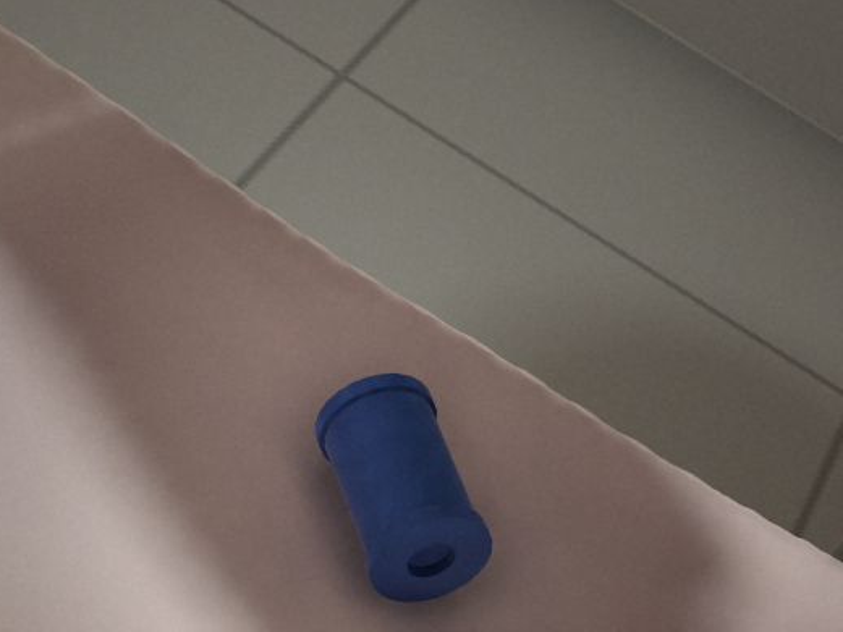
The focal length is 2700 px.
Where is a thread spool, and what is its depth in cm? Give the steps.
Location: (426, 519)
Edges: (359, 380), (445, 594)
Apparent span = √((445 − 359)² + (594 − 380)²) = 231 px
True span ≈ 4.0 cm
Distance = focal length × true span / apparent span = 2700 × 4.0 / 231 = 46.8 cm
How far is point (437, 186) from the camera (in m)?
1.987
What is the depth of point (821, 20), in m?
2.231
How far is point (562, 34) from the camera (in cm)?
222.6
